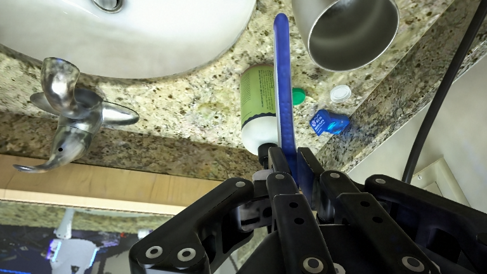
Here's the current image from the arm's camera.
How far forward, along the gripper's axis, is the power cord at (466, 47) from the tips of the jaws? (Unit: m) 0.089 metres
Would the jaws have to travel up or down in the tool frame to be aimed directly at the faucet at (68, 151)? Down
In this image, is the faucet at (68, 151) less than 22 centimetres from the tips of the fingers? No
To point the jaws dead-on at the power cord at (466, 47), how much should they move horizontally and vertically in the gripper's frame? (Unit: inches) 6.6 inches right, 2.6 inches up
